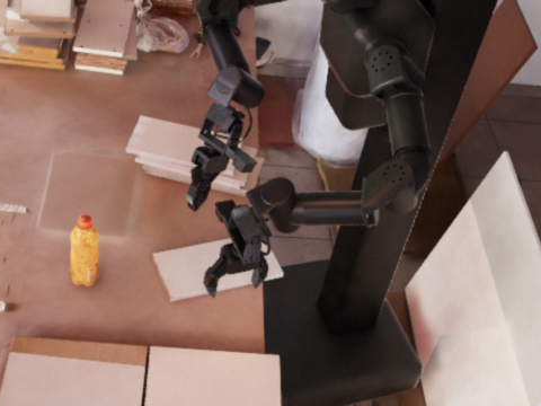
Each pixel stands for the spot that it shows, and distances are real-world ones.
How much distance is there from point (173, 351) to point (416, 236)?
195.5 centimetres

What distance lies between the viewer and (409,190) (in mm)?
1836

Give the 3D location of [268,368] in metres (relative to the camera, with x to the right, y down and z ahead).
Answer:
(-0.004, 0.375, 1.975)

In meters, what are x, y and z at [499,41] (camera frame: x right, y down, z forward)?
(0.865, -0.610, 3.270)

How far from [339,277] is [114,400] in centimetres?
119.3

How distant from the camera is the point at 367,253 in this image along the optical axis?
2757 mm

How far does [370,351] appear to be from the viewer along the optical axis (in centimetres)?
301.2

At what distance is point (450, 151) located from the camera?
128.59 inches

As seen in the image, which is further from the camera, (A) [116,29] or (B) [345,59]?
(A) [116,29]

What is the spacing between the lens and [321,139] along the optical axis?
3934 millimetres

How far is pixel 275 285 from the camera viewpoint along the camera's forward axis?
316.1cm

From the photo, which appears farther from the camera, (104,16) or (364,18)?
(104,16)

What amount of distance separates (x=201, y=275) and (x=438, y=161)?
4.758ft

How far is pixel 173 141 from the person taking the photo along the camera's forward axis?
94.19 inches

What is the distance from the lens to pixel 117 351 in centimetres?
194.7

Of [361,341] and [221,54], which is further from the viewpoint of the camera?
[361,341]

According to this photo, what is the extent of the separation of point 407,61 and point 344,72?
0.742 ft
